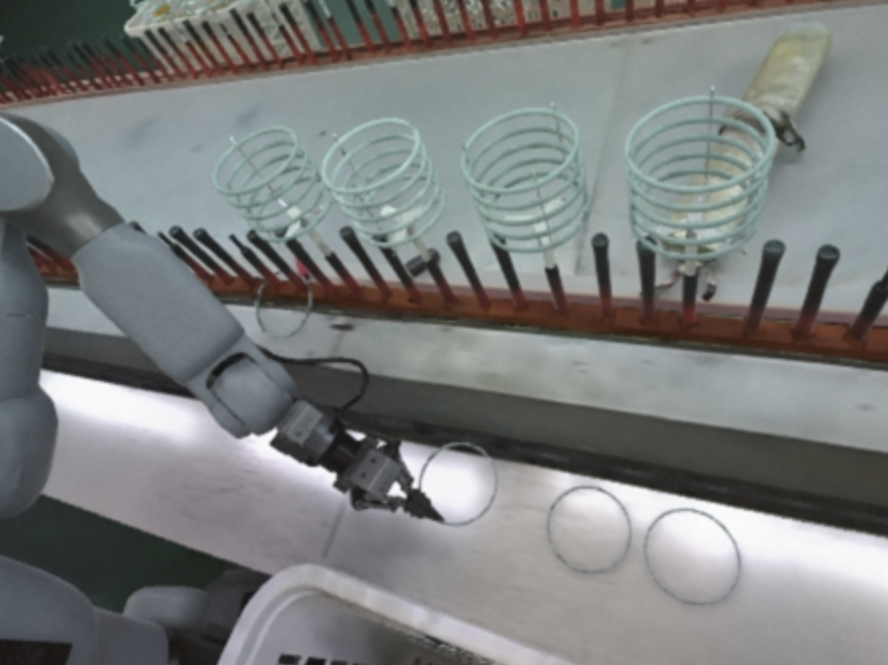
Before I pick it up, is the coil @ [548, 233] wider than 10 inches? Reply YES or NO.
NO
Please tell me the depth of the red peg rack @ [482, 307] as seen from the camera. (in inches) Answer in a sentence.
I'd estimate 28.8 inches.
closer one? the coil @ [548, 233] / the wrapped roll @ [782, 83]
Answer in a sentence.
The coil sits closer.
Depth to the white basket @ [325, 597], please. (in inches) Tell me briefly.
Maybe 26.8 inches.
